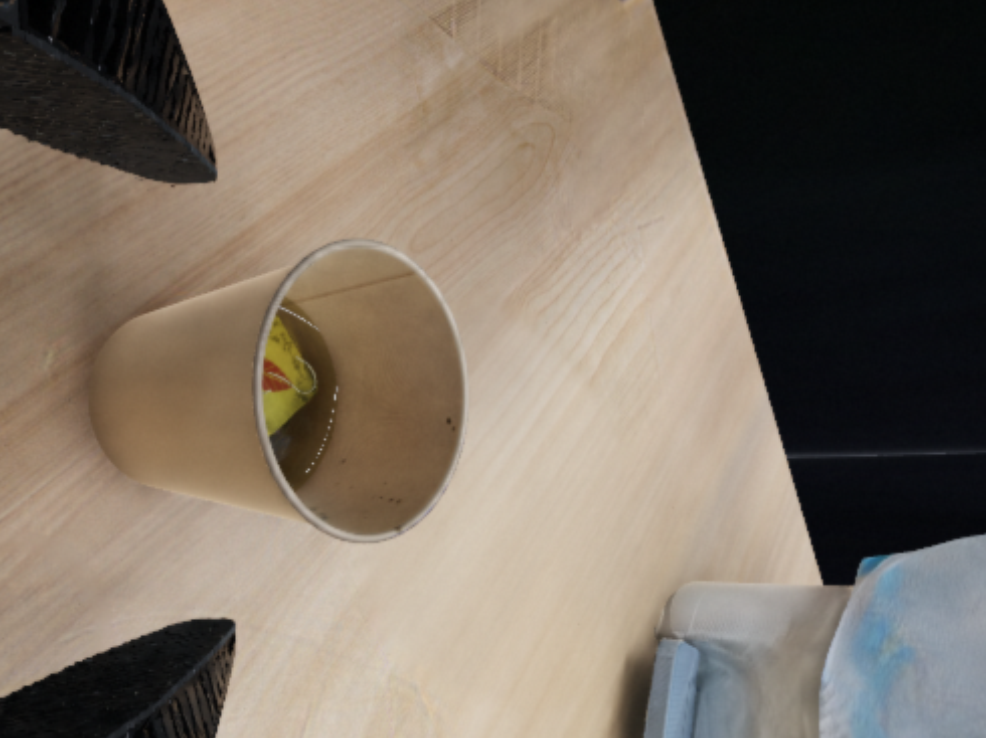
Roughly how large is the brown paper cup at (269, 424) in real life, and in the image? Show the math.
Actual size ~ 9.6 cm
Endpoints: (132, 478), (464, 350)
Size in the image = sqrt((464 - 132)**2 + (478 - 350)**2) = 356 px
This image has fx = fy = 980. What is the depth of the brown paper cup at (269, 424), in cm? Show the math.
Depth = focal length * actual size / size in the image = 980 * 9.6 / 356 = 26.4 cm
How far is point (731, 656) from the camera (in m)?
0.500
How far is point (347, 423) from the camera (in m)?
0.288
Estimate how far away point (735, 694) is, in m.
0.495
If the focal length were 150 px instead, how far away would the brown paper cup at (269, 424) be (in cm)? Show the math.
Depth = focal length * actual size / size in the image = 150 * 9.6 / 356 = 4.0 cm
